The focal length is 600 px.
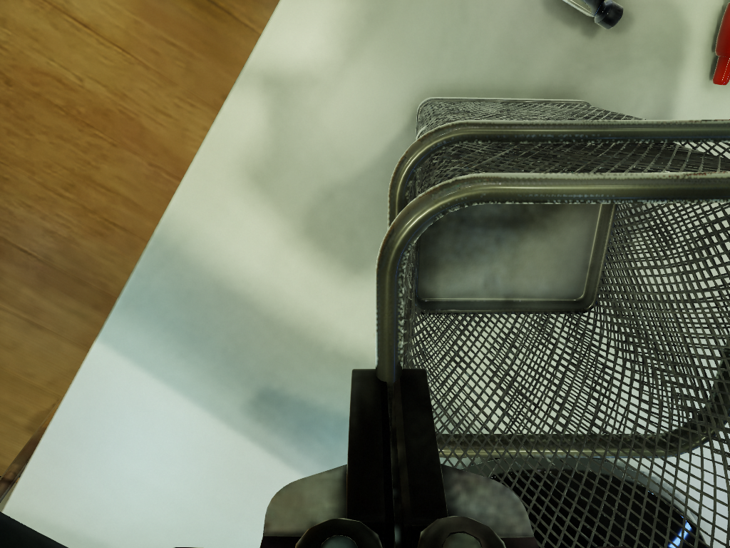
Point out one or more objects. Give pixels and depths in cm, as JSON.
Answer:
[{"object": "small mesh bin", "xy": [549, 222], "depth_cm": 21.4}]

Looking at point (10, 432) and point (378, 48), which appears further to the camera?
point (10, 432)

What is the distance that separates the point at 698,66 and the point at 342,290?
6.72 inches

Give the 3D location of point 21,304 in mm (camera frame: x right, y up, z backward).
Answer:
(-644, -57, -1125)

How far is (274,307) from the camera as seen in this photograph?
0.281 metres

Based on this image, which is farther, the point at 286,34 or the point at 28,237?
the point at 28,237

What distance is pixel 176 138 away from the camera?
0.986 meters

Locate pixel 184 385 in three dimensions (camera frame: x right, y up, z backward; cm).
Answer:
(-9.1, -5.6, -30.2)

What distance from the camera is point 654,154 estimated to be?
0.464 ft

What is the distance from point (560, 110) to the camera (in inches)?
7.79

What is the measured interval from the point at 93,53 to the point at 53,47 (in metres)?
0.060

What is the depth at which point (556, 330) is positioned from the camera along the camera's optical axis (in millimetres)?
285

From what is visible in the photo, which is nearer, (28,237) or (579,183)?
(579,183)

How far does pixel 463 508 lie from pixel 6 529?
0.167 meters

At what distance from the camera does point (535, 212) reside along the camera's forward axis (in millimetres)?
213

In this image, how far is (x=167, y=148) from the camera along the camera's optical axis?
993 mm

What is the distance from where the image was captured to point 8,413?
4.061ft

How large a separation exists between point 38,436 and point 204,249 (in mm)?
1028
